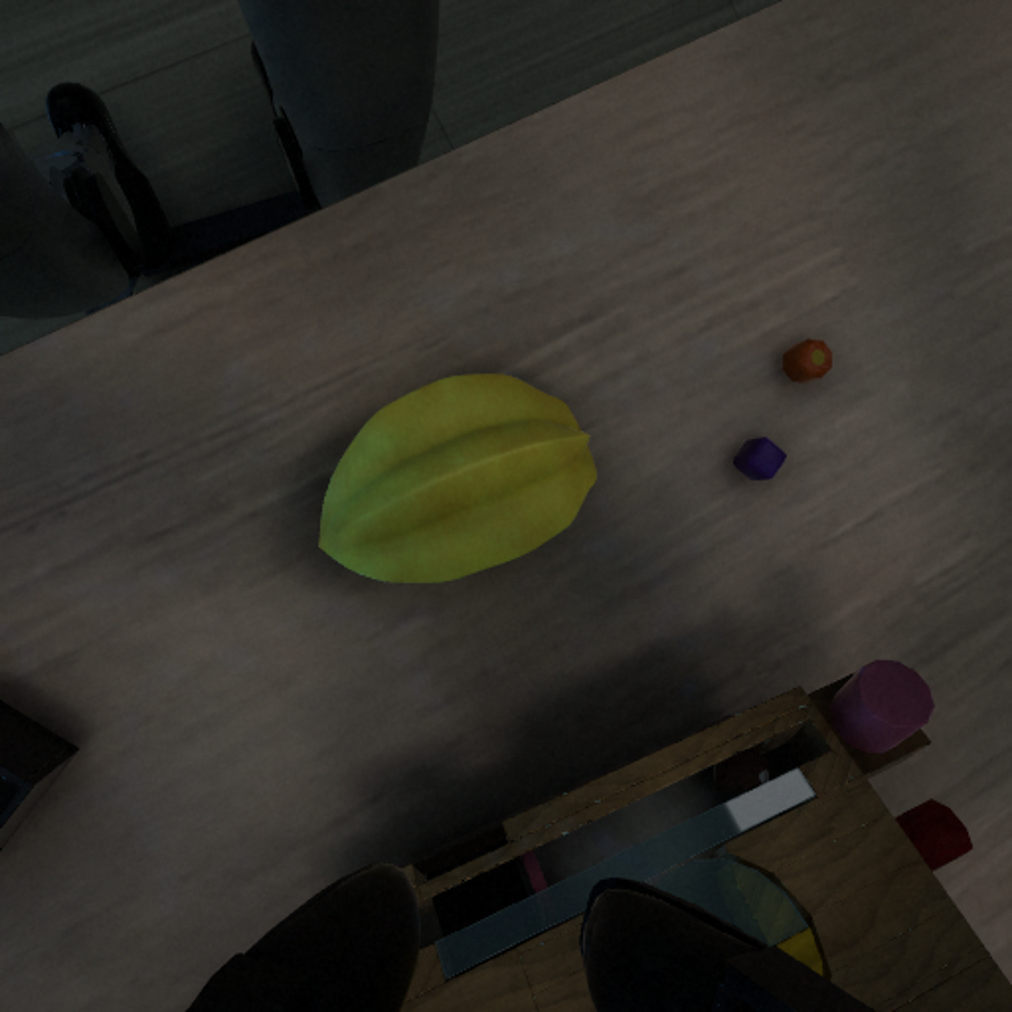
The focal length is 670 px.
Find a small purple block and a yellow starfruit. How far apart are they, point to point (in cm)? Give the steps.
Small purple block: pixel (769, 461), depth ≈ 26.9 cm
Yellow starfruit: pixel (477, 501), depth ≈ 21.4 cm
Gap in the image plane ≈ 11.6 cm
Depth gap = 26.9 - 21.4 = 5.5 cm
Distance = sqrt(gap in the image plane^2 + depth gap^2) = sqrt(11.6^2 + 5.5^2) = 12.8 cm
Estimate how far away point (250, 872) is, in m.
0.24
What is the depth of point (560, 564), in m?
0.27
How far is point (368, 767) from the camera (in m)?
0.25
